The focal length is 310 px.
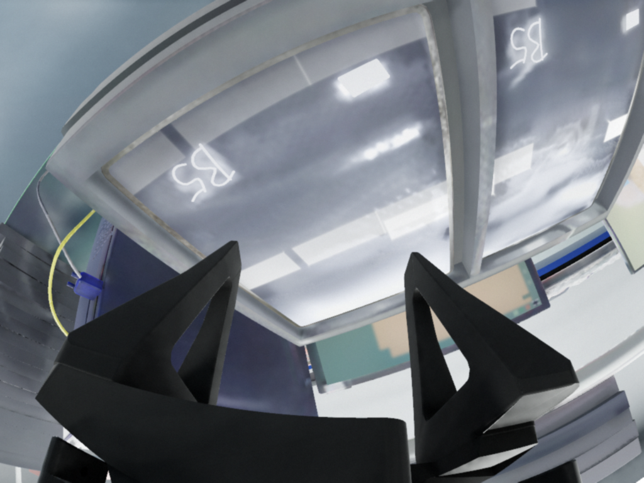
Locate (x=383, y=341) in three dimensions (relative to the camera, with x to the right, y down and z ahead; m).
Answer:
(0.113, 0.183, 0.540)

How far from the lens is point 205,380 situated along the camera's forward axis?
0.093m

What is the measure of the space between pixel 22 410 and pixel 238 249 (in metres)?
0.749

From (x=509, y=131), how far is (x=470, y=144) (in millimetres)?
30

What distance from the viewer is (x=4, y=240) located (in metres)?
0.473

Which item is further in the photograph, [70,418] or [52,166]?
[52,166]

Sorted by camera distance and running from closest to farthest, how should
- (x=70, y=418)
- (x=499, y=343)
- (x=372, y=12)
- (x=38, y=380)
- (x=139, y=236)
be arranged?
1. (x=70, y=418)
2. (x=499, y=343)
3. (x=372, y=12)
4. (x=139, y=236)
5. (x=38, y=380)

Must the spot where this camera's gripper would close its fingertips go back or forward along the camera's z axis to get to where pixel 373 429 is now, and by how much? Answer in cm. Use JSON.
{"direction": "back", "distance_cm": 8.1}

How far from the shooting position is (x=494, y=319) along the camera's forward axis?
2.73 inches

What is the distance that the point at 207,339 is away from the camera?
10.1cm

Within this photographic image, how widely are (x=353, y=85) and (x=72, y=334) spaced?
0.136 meters

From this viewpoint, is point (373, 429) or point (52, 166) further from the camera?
point (52, 166)

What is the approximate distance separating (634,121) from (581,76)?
5.05 inches

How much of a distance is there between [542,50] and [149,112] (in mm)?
197

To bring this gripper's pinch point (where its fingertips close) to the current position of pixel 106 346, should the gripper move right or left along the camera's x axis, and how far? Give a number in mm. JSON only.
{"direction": "left", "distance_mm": 43}

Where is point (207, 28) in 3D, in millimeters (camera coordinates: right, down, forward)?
(-42, -78, 91)

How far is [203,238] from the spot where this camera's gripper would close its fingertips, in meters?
0.100

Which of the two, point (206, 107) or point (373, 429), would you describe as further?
point (206, 107)

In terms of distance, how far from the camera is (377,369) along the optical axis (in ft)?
1.719

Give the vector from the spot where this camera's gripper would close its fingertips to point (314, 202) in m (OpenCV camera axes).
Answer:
(-0.005, -0.030, 0.060)

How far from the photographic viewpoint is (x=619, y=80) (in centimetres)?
13.1

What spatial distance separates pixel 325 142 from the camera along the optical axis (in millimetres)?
150

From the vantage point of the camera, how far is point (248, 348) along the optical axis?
530 millimetres

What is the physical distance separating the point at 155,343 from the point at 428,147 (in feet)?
0.531

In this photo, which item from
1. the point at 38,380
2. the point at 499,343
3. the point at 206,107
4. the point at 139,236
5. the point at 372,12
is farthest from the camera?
the point at 38,380

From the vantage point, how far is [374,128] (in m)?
0.149

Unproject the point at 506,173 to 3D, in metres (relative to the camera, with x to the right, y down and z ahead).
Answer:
(0.133, -0.049, 0.194)
